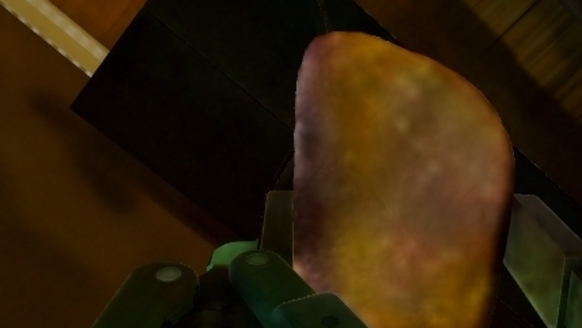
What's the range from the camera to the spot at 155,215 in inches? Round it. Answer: around 36 inches
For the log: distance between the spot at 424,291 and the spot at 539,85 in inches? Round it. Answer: around 44 inches
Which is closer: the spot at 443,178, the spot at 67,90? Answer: the spot at 443,178
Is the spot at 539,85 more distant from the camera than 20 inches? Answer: yes
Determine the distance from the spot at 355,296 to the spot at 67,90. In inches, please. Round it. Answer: around 37 inches
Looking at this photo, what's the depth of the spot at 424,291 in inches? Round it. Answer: around 7 inches
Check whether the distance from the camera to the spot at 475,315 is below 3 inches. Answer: no
